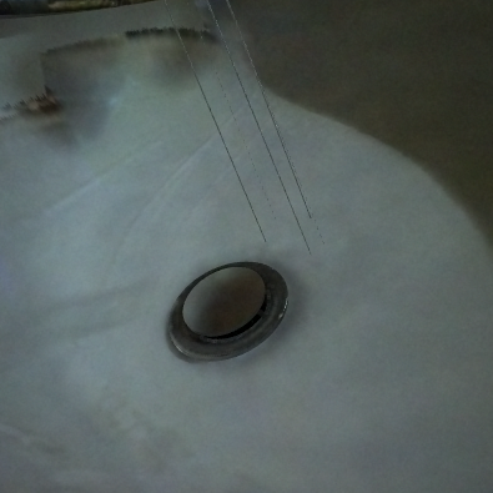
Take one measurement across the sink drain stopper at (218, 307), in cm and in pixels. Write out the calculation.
Actual span ≈ 3.8 cm
Edge pixels: (186, 324), (264, 284)
Span in pixels = √((264 − 186)² + (324 − 284)²) = 88 px
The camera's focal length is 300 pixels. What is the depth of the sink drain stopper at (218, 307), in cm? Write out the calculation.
Depth = focal length × actual span / span in pixels = 300 × 3.8 / 88 = 13.0 cm
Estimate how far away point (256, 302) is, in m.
0.13
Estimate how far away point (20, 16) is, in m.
0.20
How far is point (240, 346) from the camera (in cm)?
11.8
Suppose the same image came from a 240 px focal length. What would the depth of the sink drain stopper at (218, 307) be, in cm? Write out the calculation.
Depth = focal length × actual span / span in pixels = 240 × 3.8 / 88 = 10.4 cm
